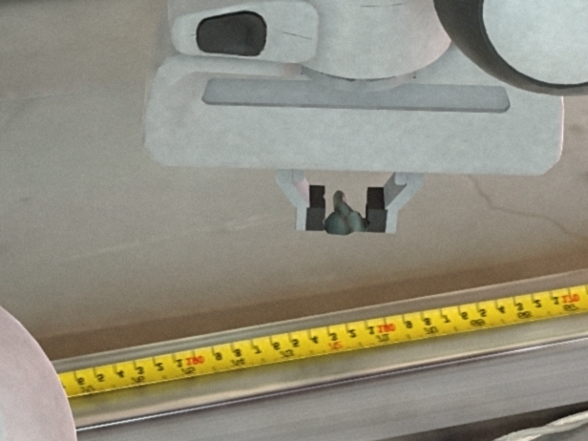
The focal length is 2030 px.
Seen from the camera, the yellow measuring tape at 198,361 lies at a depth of 102 centimeters.
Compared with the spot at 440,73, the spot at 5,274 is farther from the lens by 22 centimeters.
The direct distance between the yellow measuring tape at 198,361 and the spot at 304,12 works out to 21 centimeters.
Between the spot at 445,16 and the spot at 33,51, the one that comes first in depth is the spot at 445,16.
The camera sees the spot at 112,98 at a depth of 128 centimeters.
